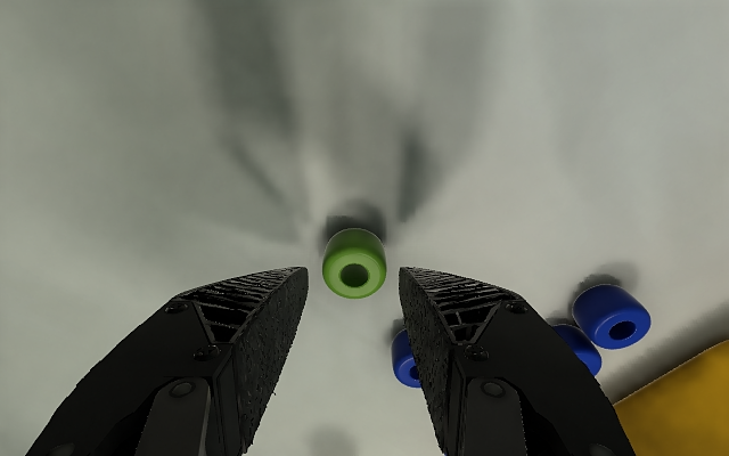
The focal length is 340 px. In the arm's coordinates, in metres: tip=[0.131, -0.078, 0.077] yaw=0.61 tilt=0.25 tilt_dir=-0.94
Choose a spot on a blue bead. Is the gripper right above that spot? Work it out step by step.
Blue bead: pixel (620, 330)
Where the gripper would land: (354, 249)
Gap right in the image ≈ 0.127 m
Gap up in the image ≈ -0.038 m
Image right, in the arm's axes = (cos(yaw), sin(yaw)) = (cos(0.61), sin(0.61)) = (0.820, 0.573)
Image up, in the arm's axes = (-sin(yaw), cos(yaw)) = (-0.573, 0.820)
Move = gap right × image right + gap up × image up = 0.127 × (0.820, 0.573) + (-0.038) × (-0.573, 0.820) = (0.126, 0.042) m
New position = tip + move = (0.131, -0.078) + (0.126, 0.042) = (0.257, -0.036) m
Length of the move = √(0.126² + 0.042²) = 0.133 m
Lined up (within 0.02 m)? 0.133 ≥ 0.02, so no
